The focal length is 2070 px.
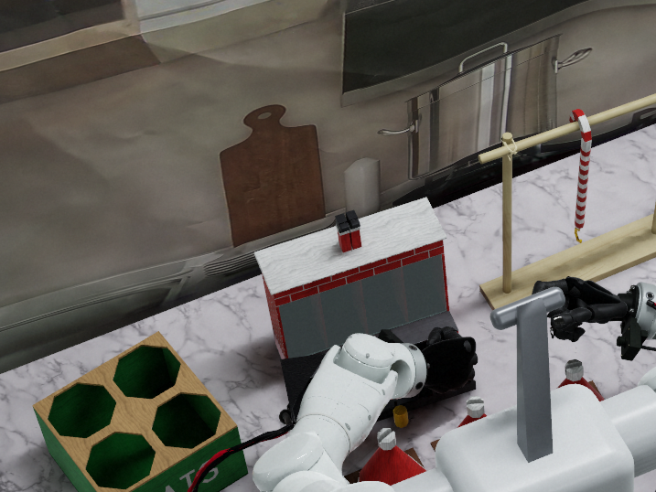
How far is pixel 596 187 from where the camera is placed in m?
3.440

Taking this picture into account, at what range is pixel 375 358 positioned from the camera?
295.2 centimetres

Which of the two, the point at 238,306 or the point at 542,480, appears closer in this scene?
the point at 542,480

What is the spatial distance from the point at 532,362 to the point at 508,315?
0.061 metres

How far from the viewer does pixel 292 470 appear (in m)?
2.667

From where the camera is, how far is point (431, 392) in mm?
3196

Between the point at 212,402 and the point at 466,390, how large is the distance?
1.311 ft

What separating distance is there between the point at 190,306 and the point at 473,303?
45.8 cm

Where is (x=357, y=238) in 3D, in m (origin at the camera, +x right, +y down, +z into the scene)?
(0.044, -0.012, 3.088)

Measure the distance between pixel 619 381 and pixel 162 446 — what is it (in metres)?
0.711

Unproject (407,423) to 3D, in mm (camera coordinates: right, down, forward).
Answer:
(121, 271, 3157)

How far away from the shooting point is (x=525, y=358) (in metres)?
2.383

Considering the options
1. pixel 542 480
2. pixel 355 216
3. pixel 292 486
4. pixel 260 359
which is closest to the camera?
pixel 542 480

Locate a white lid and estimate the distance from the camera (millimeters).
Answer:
(389, 229), 3123 millimeters

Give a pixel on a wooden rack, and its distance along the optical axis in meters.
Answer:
[593, 265], 3.315 meters

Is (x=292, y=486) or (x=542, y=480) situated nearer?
(x=542, y=480)

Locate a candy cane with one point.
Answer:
[584, 150]

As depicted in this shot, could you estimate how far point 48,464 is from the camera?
3192 mm

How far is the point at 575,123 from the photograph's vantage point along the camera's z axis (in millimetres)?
3041

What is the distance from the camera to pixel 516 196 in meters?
3.446
